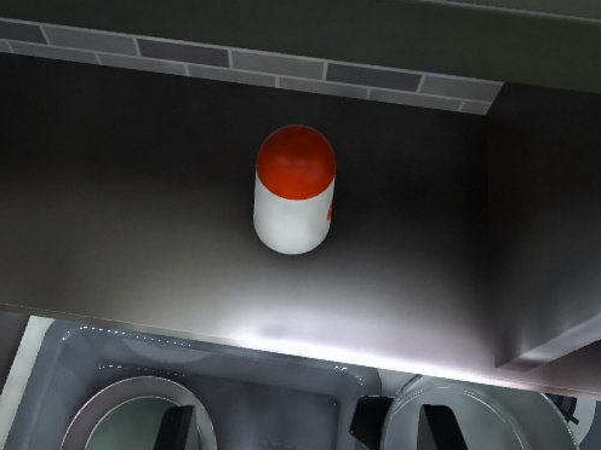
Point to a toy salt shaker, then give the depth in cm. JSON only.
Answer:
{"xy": [293, 184], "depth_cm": 18.2}

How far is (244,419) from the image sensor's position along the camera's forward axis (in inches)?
17.88

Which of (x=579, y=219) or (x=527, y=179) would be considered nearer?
(x=579, y=219)

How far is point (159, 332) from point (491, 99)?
0.610 ft

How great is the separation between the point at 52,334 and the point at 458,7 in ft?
1.362

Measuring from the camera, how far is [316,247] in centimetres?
23.2

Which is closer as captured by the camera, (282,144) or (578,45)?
(578,45)

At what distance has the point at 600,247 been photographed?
14.9 cm

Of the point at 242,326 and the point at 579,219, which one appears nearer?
the point at 579,219

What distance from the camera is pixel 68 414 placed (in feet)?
1.390

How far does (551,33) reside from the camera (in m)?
0.063

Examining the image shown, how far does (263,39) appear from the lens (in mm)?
70

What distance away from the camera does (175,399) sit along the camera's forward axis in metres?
0.454

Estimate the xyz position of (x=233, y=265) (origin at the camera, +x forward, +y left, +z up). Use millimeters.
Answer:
(226, 28, -17)

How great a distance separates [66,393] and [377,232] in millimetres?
309

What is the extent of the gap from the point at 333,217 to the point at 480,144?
0.273 feet

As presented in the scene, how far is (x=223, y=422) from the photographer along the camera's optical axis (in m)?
0.452

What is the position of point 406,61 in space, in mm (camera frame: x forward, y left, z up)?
(70, -14, 22)
